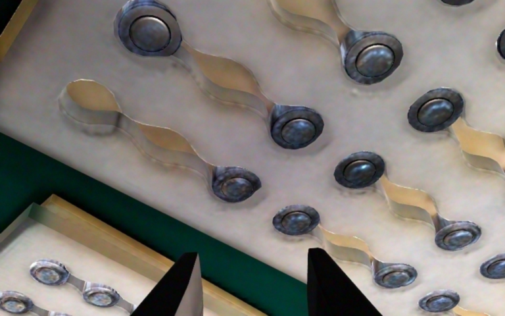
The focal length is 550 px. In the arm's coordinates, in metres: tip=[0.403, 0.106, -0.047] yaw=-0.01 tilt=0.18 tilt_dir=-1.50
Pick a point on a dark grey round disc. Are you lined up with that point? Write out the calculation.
Dark grey round disc: pixel (365, 58)
Where the gripper would land: (251, 193)
Gap right in the image ≈ 0.024 m
Gap up in the image ≈ 0.037 m
Image right, in the arm's axes = (cos(yaw), sin(yaw)) = (cos(-0.01), sin(-0.01)) = (1.000, -0.010)
Image up, in the arm's axes = (-sin(yaw), cos(yaw)) = (0.010, 1.000)
Move = gap right * image right + gap up * image up = 0.024 * (1.000, -0.010) + 0.037 * (0.010, 1.000) = (0.024, 0.037) m
Goal = tip + move = (0.403, 0.106) + (0.024, 0.037) = (0.427, 0.143) m
Distance to move = sqrt(0.024^2 + 0.037^2) = 0.044 m
Lined up (within 0.02 m)? 0.044 >= 0.02, so no
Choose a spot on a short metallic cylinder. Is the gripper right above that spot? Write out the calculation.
Short metallic cylinder: pixel (359, 175)
Where the gripper would land: (251, 193)
Gap right in the image ≈ 0.026 m
Gap up in the image ≈ 0.005 m
Image right, in the arm's axes = (cos(yaw), sin(yaw)) = (cos(-0.01), sin(-0.01)) = (1.000, -0.010)
Image up, in the arm's axes = (-sin(yaw), cos(yaw)) = (0.010, 1.000)
Move = gap right * image right + gap up * image up = 0.026 * (1.000, -0.010) + 0.005 * (0.010, 1.000) = (0.026, 0.005) m
Goal = tip + move = (0.403, 0.106) + (0.026, 0.005) = (0.429, 0.111) m
Distance to move = sqrt(0.026^2 + 0.005^2) = 0.026 m
Lined up (within 0.02 m)? 0.026 >= 0.02, so no
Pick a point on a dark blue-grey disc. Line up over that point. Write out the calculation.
Dark blue-grey disc: pixel (159, 33)
Where the gripper would land: (251, 193)
Gap right in the image ≈ -0.016 m
Gap up in the image ≈ 0.045 m
Image right, in the arm's axes = (cos(yaw), sin(yaw)) = (cos(-0.01), sin(-0.01)) = (1.000, -0.010)
Image up, in the arm's axes = (-sin(yaw), cos(yaw)) = (0.010, 1.000)
Move = gap right * image right + gap up * image up = -0.016 * (1.000, -0.010) + 0.045 * (0.010, 1.000) = (-0.016, 0.045) m
Goal = tip + move = (0.403, 0.106) + (-0.016, 0.045) = (0.387, 0.151) m
Distance to move = sqrt((-0.016)^2 + 0.045^2) = 0.048 m
Lined up before moving (within 0.02 m)? 0.048 >= 0.02, so no
